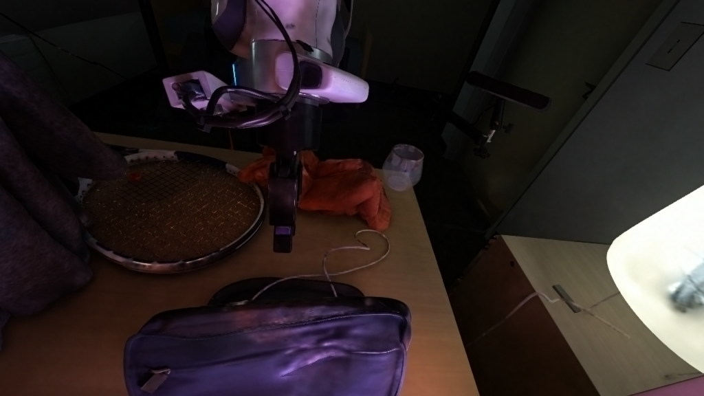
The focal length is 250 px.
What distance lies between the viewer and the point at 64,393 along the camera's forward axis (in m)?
0.277

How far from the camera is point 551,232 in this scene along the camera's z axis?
4.103 feet

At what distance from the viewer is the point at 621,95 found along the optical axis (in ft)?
3.337

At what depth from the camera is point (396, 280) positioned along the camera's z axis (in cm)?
45.5

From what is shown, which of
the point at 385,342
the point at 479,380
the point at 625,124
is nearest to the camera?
the point at 385,342

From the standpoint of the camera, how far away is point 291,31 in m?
0.238

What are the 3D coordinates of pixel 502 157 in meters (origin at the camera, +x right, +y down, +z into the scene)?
(1.084, -0.290, 1.832)

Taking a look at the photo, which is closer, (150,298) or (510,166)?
(150,298)

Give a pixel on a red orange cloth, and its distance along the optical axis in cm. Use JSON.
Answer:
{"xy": [356, 185], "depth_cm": 47.1}

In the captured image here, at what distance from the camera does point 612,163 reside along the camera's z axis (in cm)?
101.7

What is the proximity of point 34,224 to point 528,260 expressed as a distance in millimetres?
834

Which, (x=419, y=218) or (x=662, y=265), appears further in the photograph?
(x=419, y=218)

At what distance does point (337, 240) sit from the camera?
0.498 meters

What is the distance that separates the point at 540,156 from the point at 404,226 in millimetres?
1414

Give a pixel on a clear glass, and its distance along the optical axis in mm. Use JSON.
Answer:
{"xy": [405, 159], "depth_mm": 577}

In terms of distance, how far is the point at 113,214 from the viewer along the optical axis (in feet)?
1.500

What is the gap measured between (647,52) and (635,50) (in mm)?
38

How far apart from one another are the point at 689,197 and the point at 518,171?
1.418m

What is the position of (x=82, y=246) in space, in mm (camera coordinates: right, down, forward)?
(-389, 70, 367)
